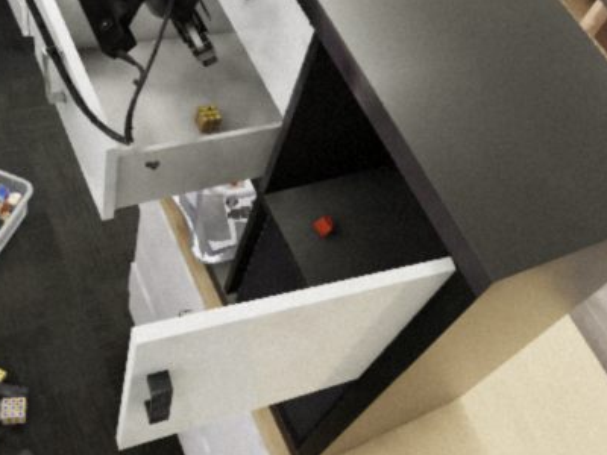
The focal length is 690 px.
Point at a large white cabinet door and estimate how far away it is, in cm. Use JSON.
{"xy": [325, 334], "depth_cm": 75.1}
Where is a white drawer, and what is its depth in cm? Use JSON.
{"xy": [275, 11], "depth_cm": 92.3}
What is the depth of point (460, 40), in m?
0.875
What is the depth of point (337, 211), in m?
1.141
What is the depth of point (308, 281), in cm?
105.1
